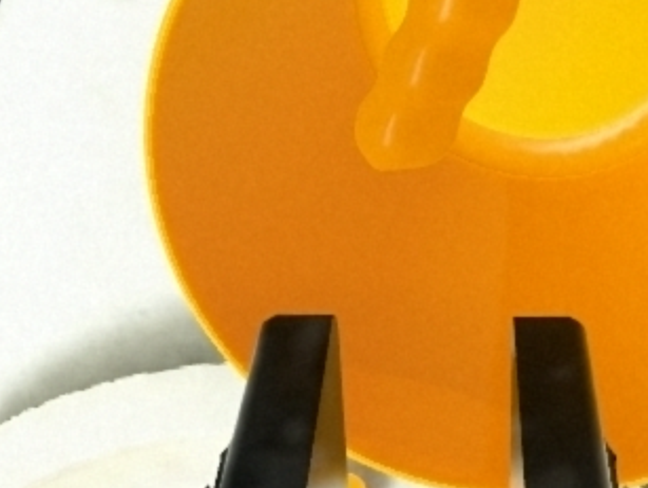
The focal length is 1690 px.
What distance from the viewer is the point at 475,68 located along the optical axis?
0.701 feet

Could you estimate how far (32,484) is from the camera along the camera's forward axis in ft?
0.878

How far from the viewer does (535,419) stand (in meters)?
0.129

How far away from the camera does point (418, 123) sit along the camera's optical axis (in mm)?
218

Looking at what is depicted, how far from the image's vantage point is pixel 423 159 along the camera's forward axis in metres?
0.222

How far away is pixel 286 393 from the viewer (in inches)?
5.29

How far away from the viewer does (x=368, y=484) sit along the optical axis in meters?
0.278

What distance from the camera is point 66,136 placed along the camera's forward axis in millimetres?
264

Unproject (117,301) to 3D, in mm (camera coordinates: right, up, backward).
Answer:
(-33, -9, -274)

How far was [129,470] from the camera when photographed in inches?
10.88
